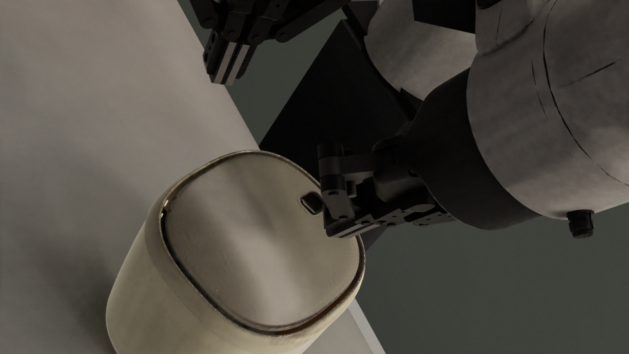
Is the camera more than 690 mm away from the spot at (254, 286)? (Y/N)
Answer:
N.
Which sits in front relative to the camera, the spot at (401, 63) or the spot at (59, 201)? Reply in plain English.
Answer:
Comparing how far the spot at (401, 63) and the spot at (59, 201) are from the camera, the nearer is the spot at (59, 201).
Check whether the distance from the camera to the spot at (575, 296) exceeds 3000 mm. (Y/N)
Answer:
N.
Need depth of the spot at (430, 339) from the camera. [millimetres] Reply in plain English.
Answer:
The distance between the lens and the spot at (430, 339) is 1830 mm.
Say the depth of the spot at (378, 296). [millimetres] Reply in plain English.
Answer:
From the look of it, the spot at (378, 296) is 1835 mm from the camera.
